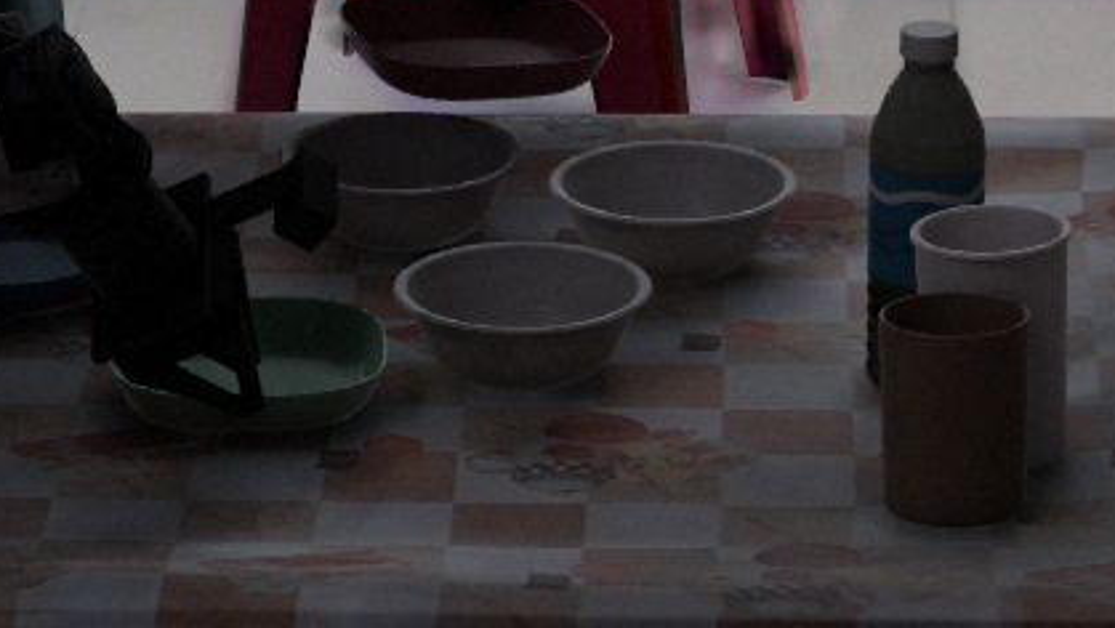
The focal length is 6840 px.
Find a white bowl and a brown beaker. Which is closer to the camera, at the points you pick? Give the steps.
White bowl: pixel (693, 206), depth ≈ 378.8 cm
Brown beaker: pixel (964, 472), depth ≈ 336.3 cm
Comparison: 336.3 < 378.8
Closer: brown beaker
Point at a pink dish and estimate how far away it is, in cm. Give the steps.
Position in the image: (381, 25)
Edge pixels: (351, 42), (611, 42)
Span in pixels = 611 − 351 = 260 px
Real span ≈ 14.7 cm
Distance from the camera = focal length × real span / span in pixels = 6840 × 14.7 / 260 = 386.7 cm
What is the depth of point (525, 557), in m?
3.342
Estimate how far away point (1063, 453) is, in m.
3.464
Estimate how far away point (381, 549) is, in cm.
335.6
